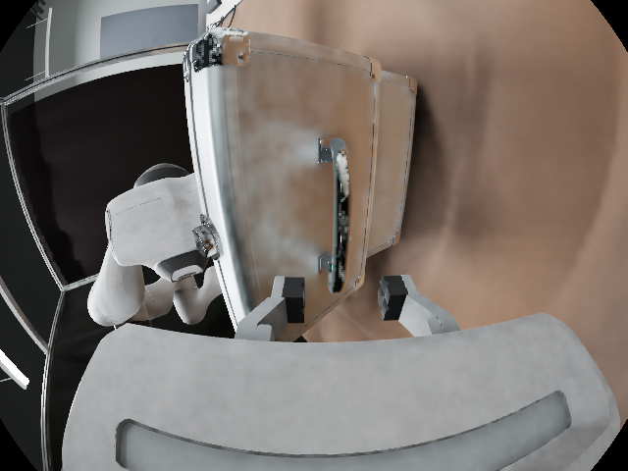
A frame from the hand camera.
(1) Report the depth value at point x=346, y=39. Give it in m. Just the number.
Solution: 0.328
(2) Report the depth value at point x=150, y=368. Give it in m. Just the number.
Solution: 0.061
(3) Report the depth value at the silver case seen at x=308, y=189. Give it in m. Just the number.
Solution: 0.168
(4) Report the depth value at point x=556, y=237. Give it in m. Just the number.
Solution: 0.179
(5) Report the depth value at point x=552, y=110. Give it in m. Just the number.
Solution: 0.144
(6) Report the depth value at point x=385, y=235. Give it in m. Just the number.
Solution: 0.350
